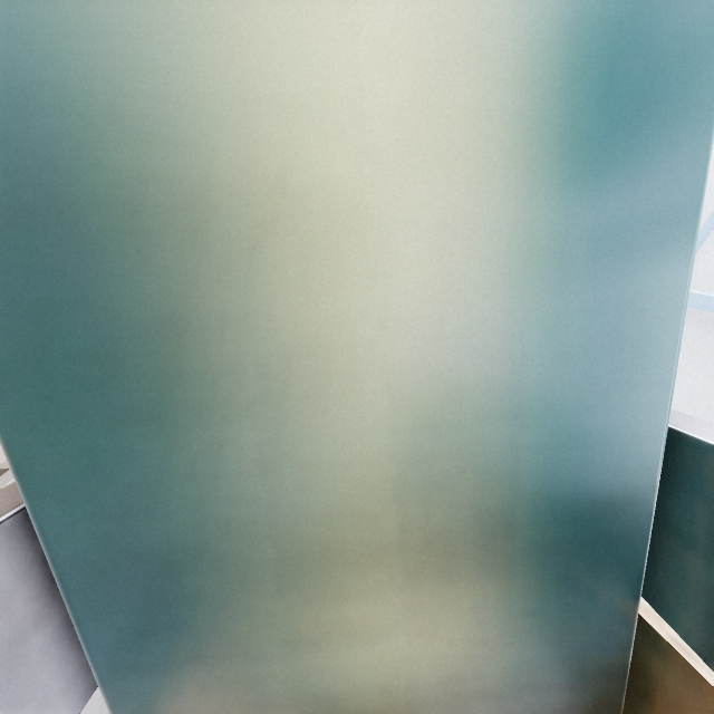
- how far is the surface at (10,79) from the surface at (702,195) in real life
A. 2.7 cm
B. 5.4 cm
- B. 5.4 cm
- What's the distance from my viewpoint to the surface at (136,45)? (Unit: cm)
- 1.5 cm
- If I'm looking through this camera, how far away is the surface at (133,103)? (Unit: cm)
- 1.5 cm
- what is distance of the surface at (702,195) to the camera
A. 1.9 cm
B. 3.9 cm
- A. 1.9 cm
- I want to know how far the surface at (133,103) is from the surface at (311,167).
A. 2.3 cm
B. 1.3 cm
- B. 1.3 cm
